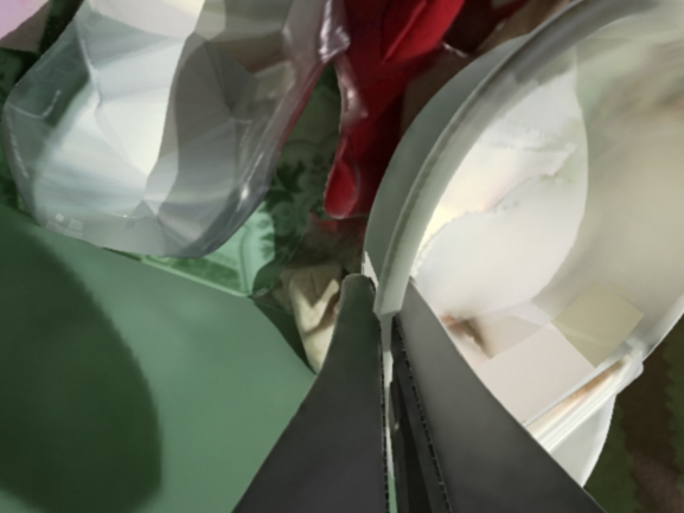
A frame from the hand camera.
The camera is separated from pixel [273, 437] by 0.440 m.
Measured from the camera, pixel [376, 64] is 0.420 m away.
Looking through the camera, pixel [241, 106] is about 0.431 m away.
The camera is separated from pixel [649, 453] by 0.469 m.
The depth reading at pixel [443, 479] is 0.066 m.
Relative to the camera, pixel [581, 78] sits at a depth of 0.145 m.
